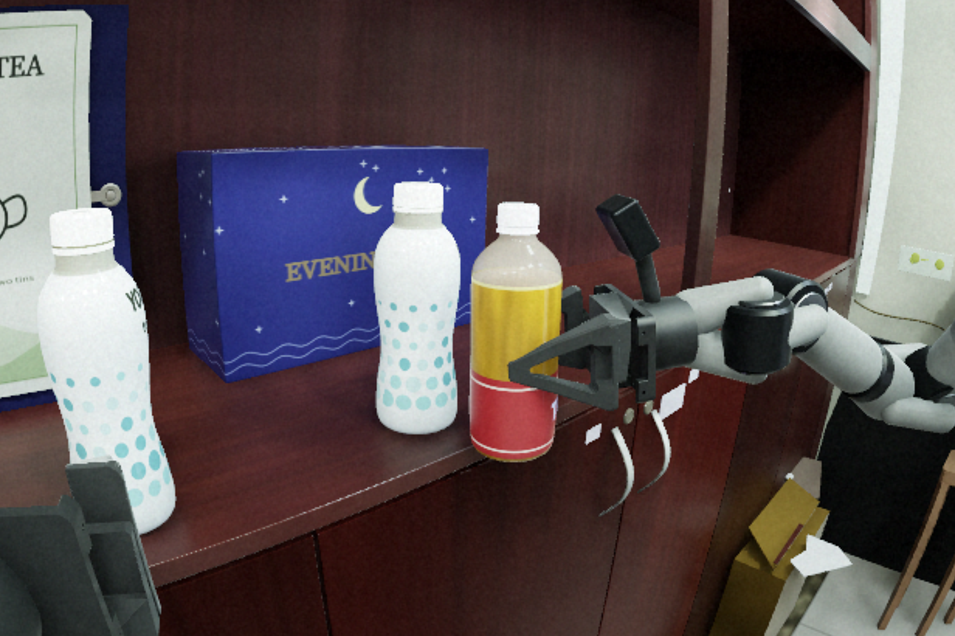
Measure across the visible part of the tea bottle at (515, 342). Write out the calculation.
True size ~ 16.6 cm
Edges: (513, 462), (517, 234)
Size in the image = sqrt((517 - 513)**2 + (462 - 234)**2) = 228 px
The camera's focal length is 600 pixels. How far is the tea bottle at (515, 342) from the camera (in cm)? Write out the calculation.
Depth = focal length * true size / size in the image = 600 * 16.6 / 228 = 43.7 cm
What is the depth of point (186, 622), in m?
0.316
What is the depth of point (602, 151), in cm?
117.9
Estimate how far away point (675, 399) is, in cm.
73.8
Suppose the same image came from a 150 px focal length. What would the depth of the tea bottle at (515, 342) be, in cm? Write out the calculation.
Depth = focal length * true size / size in the image = 150 * 16.6 / 228 = 10.9 cm
